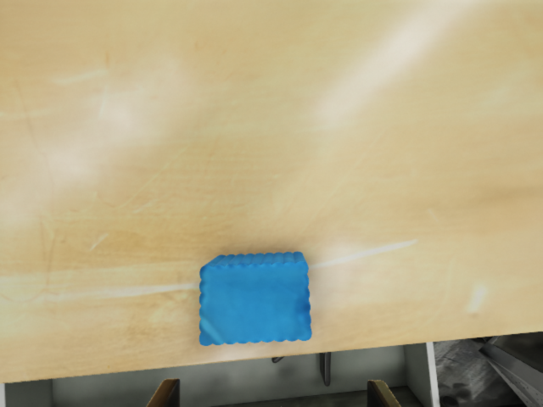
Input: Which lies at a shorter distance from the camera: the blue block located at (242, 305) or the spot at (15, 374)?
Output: The blue block located at (242, 305).
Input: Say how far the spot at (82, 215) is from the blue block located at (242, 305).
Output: Around 5.2 in.
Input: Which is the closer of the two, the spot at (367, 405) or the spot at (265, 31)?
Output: The spot at (367, 405).
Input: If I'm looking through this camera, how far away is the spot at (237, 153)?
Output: Around 5.8 in.
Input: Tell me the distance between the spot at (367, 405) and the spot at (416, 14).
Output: Around 9.9 in.
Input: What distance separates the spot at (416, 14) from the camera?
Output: Around 6.0 in.
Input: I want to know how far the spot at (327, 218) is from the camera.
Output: Around 5.8 in.
